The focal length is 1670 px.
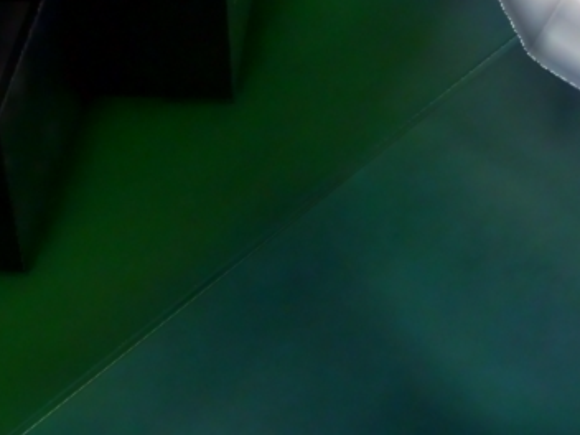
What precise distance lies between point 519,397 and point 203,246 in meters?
0.121

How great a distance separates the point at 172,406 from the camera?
51.0cm

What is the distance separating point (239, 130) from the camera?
608 mm

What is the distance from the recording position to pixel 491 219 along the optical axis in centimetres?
56.7

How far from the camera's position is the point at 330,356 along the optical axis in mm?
523

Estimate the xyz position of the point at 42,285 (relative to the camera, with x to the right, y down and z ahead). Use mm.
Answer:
(-83, 23, 552)

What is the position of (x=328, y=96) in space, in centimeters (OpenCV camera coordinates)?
(1.4, -4.5, 62.1)

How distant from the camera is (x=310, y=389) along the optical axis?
20.20 inches

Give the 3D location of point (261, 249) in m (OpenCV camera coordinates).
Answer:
(-0.010, 0.011, 0.560)

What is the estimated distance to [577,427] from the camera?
0.499 meters

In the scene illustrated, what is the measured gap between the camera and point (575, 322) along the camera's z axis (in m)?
0.531

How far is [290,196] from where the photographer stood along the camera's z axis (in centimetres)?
58.0

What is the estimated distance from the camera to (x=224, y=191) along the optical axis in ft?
1.915
